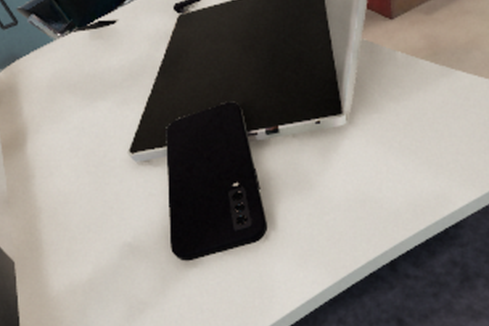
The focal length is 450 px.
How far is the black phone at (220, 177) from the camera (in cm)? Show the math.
Real size ≈ 8.0 cm
Opposite edges: (169, 190), (255, 170)
Size in pixels = √((255 − 169)² + (190 − 170)²) = 88 px
Depth = focal length × real size / size in pixels = 450 × 8.0 / 88 = 40.9 cm
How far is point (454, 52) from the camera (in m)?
1.516
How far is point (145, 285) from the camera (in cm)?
36.1
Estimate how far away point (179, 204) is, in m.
0.389
